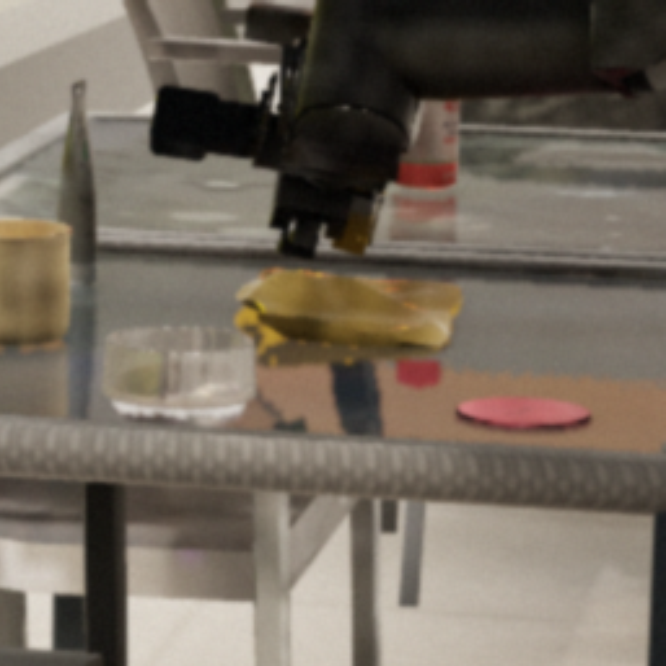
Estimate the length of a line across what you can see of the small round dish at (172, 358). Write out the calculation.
Real size ~ 10.6 cm
Edge pixels: (104, 367), (255, 367)
Size in the image = 255 - 104 = 151 px
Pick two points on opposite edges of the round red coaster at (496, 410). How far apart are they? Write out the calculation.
Real size ~ 9.1 cm
Edge pixels: (456, 412), (587, 412)
Size in the image = 587 - 456 = 131 px
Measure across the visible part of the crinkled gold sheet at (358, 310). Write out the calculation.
Real size ~ 16.6 cm
Edge pixels: (238, 300), (450, 318)
Size in the image = sqrt((450 - 238)**2 + (318 - 300)**2) = 213 px
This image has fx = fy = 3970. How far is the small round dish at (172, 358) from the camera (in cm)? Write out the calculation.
Depth = focal length * real size / size in the image = 3970 * 10.6 / 151 = 278.7 cm
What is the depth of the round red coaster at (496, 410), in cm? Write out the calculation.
Depth = focal length * real size / size in the image = 3970 * 9.1 / 131 = 275.8 cm
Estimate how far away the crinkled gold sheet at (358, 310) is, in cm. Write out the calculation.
Depth = focal length * real size / size in the image = 3970 * 16.6 / 213 = 309.4 cm
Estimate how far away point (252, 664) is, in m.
4.791
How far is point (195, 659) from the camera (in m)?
4.812
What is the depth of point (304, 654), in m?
4.841
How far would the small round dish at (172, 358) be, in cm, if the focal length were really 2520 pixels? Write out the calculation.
Depth = focal length * real size / size in the image = 2520 * 10.6 / 151 = 176.9 cm
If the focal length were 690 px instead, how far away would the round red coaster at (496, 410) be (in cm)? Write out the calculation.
Depth = focal length * real size / size in the image = 690 * 9.1 / 131 = 47.9 cm
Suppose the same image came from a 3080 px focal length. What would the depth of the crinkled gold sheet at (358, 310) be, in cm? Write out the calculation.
Depth = focal length * real size / size in the image = 3080 * 16.6 / 213 = 240.0 cm
